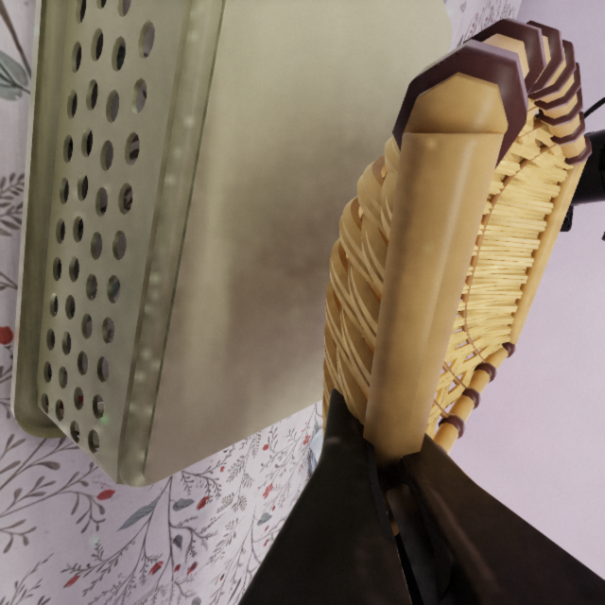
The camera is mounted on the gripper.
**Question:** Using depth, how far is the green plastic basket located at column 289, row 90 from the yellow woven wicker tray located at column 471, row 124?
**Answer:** 4.0 in

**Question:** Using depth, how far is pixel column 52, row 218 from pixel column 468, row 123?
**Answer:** 6.3 in

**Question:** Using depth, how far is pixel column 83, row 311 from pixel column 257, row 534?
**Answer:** 16.1 in

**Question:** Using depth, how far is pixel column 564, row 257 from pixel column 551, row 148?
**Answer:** 20.8 in

